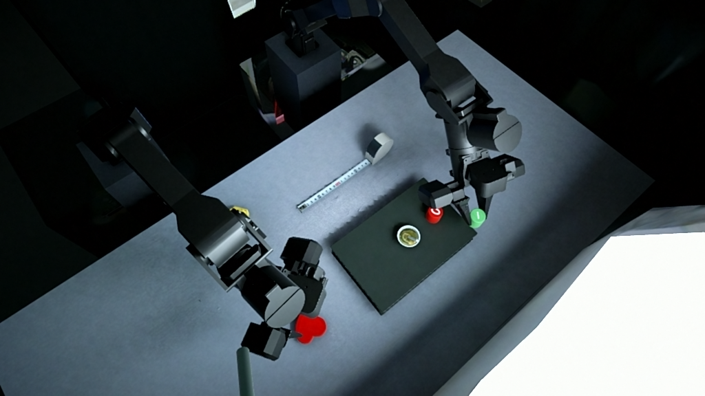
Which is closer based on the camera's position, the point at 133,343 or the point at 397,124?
the point at 133,343

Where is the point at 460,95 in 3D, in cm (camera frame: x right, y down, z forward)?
(16.9, -16.0, 68.1)

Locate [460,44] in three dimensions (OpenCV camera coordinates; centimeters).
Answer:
(28.0, -39.7, 112.1)

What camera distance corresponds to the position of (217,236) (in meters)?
0.521

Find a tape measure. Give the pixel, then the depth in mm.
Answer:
[372,149], 922 mm

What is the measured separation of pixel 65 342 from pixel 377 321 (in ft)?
1.856

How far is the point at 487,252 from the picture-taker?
0.880 meters

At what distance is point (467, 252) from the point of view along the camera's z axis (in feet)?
2.883

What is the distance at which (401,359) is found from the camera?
2.583ft

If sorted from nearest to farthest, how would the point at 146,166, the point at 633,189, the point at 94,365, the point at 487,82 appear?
1. the point at 146,166
2. the point at 94,365
3. the point at 633,189
4. the point at 487,82

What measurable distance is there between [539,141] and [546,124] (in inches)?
2.18

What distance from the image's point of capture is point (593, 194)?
37.22 inches

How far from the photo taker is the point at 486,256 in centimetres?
87.7

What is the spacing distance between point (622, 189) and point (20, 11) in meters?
1.510

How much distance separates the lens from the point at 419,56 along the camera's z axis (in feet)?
2.256

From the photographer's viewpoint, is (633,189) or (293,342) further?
(633,189)

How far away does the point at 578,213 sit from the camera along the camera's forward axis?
92.4 centimetres

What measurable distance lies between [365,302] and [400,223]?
16.7 cm
